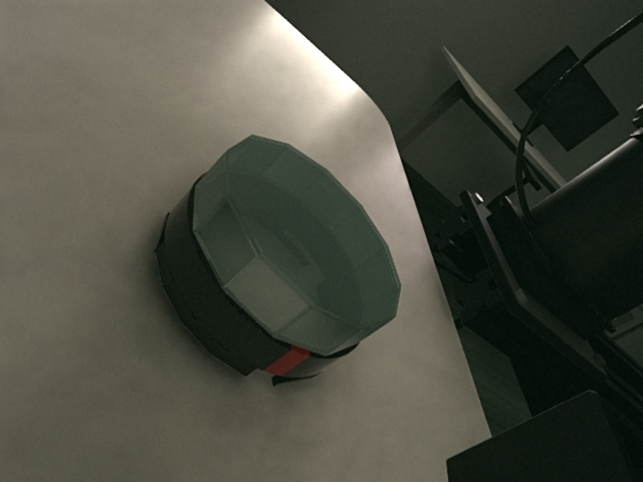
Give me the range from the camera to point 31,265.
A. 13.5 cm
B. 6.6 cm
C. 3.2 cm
A
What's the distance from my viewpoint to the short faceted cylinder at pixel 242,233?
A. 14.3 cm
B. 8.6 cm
A
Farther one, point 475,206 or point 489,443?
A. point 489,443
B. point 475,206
B
